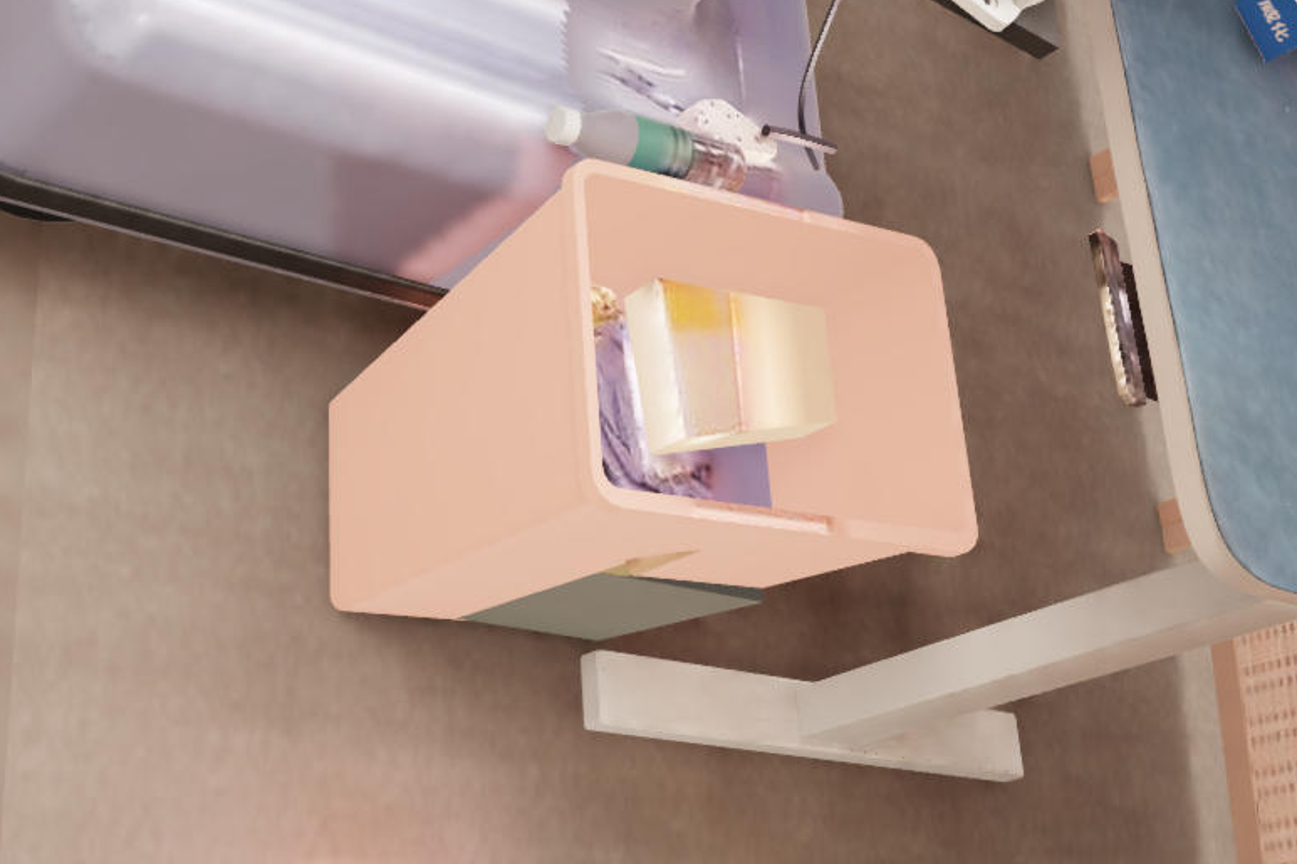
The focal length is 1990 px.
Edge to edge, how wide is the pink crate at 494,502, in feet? 2 ft
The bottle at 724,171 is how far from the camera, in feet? 5 ft
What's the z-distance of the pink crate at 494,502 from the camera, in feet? 5 ft
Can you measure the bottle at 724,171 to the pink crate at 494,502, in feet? 1 ft
